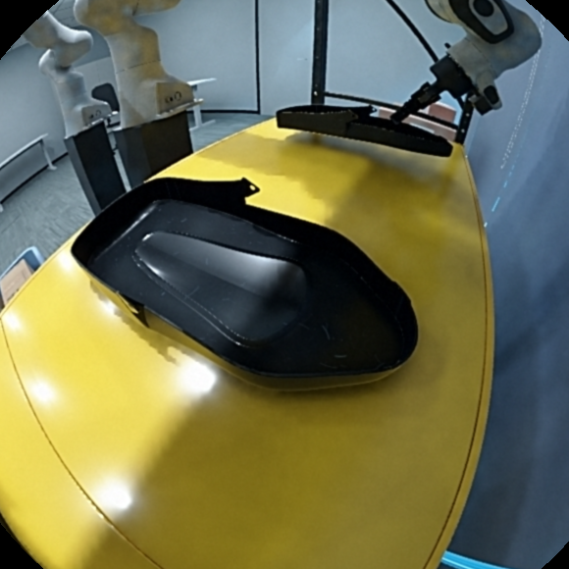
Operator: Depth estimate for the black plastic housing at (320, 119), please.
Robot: roughly 35.3 cm
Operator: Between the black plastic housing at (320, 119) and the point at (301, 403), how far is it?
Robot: roughly 40.0 cm
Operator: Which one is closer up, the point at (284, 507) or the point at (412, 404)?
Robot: the point at (284, 507)
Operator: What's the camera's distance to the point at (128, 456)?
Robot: roughly 11.7 cm
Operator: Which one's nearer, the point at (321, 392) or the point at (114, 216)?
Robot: the point at (321, 392)
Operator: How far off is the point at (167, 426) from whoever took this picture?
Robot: roughly 13.4 cm
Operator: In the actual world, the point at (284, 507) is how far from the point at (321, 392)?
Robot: roughly 7.6 cm
